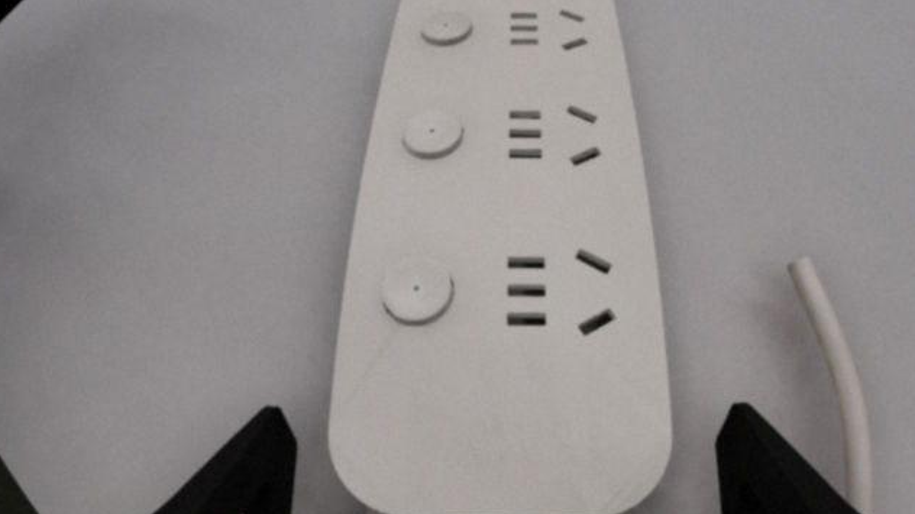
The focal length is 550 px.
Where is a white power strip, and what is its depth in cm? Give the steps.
Location: (500, 217)
Opposite edges: (347, 263), (656, 263)
Size in the image = 656 - 347 = 309 px
Real size: about 6.7 cm
Depth = focal length * real size / size in the image = 550 * 6.7 / 309 = 11.9 cm
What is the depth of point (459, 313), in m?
0.110
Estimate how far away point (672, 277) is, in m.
0.147
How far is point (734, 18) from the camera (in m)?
0.192
